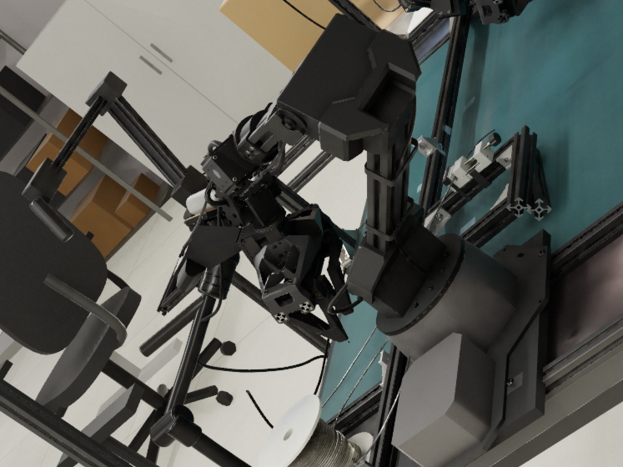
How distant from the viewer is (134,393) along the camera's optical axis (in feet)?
8.17

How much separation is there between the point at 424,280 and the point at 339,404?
1.024 ft

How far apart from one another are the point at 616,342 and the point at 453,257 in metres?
0.20

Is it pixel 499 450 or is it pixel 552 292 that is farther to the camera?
pixel 552 292

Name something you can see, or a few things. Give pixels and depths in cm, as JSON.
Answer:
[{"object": "clamp", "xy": [487, 154], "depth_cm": 147.1}]

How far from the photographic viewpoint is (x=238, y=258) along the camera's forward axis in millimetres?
1436

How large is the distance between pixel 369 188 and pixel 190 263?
29.9 centimetres

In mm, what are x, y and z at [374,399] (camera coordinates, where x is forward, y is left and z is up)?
(1375, -69, -184)

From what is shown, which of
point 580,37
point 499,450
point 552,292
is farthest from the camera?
point 580,37

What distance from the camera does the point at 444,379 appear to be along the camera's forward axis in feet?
3.68

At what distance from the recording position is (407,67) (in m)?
0.94

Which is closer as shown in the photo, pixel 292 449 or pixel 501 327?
pixel 501 327

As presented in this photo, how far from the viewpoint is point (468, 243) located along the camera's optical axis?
1226mm

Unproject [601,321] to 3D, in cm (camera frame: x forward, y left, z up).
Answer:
(112.3, -26.3, -8.0)

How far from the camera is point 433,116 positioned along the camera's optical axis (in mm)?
1902

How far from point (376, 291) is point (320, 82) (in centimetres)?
31.3

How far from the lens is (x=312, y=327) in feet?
4.26

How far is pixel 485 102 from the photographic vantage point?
1748 millimetres
